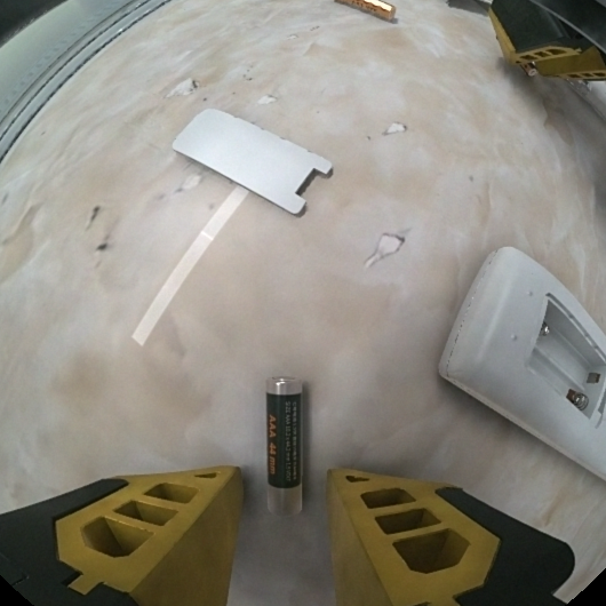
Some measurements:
1. lateral delta fingertips to the gold battery at (369, 6)
Tell me briefly.
Best guess: 4.8 cm right.
2. For the hand to aim right at the gold battery at (369, 6), up or down according to its camera? Tell me briefly.
Move up in the image.
3. By how much, and which way, is point (383, 230) off to the side of the gripper? Tell me briefly.
Just about 3.2 cm right.
4. Give me the side offset to point (411, 224), measured from the fingertips. Tell me briefly.
4.3 cm right, roughly.
5. does the gripper need to shift left to line up with point (204, 272)
True or false?
True.
6. Looking through the gripper camera, what's the vertical distance between the gripper's aim line and point (383, 230)? Tell me briefly.
Point (383, 230) is 7.6 cm up.
